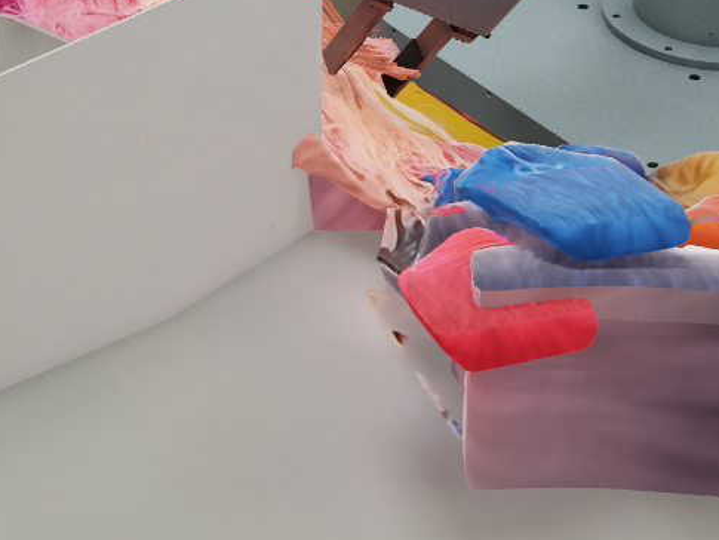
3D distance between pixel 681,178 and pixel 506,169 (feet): 0.6
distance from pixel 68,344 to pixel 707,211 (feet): 1.9
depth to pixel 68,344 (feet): 15.0
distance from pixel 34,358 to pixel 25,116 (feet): 0.8
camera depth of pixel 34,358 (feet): 14.9
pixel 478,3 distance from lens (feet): 15.8
